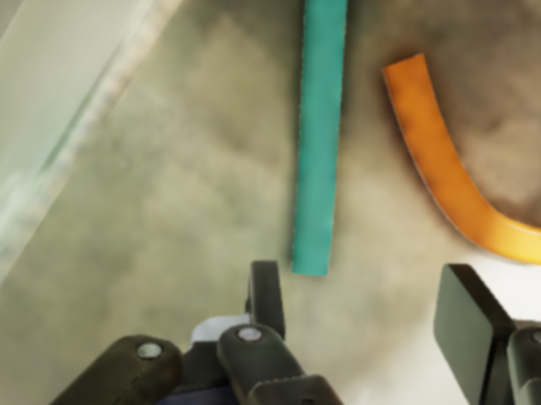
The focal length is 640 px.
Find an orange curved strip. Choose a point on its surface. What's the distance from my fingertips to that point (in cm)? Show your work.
Where the fingertips would meet: at (356, 292), depth ≈ 17.1 cm
Orange curved strip: at (407, 103), depth ≈ 25.2 cm
Forward = object depth - fingertip depth = 25.2 - 17.1 = 8.1 cm
Right of the fingertips ≈ 3.1 cm
Down from the fingertips ≈ -7.2 cm
Total distance = √(forward² + right² + down²) = √(8.1² + 3.1² + (-7.2)²) = 11.3 cm
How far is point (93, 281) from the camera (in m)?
0.28
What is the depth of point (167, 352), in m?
0.12
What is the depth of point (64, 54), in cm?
19.4
